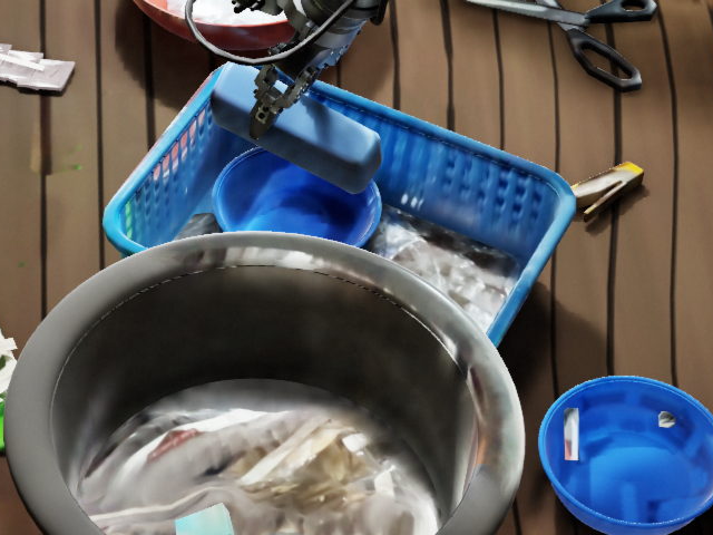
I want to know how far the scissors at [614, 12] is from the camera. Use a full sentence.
Along the camera's viewing axis, the scissors at [614, 12] are 2.98 m out.
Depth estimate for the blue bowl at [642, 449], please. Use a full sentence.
The camera is separated from the blue bowl at [642, 449] by 2.56 m.
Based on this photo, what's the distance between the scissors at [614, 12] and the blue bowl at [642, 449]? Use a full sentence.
As the crow flies, the scissors at [614, 12] to the blue bowl at [642, 449] is 0.62 m.
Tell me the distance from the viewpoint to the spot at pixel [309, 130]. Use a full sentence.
The z-distance from the camera to the spot at pixel [309, 130] is 2.21 m.
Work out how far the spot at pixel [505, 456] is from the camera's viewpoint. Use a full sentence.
Measured from the camera, the spot at pixel [505, 456] is 2.17 m away.
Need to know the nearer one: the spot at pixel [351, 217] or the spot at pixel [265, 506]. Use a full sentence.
Between the spot at pixel [265, 506] and the spot at pixel [351, 217], the nearer to the camera turns out to be the spot at pixel [265, 506].
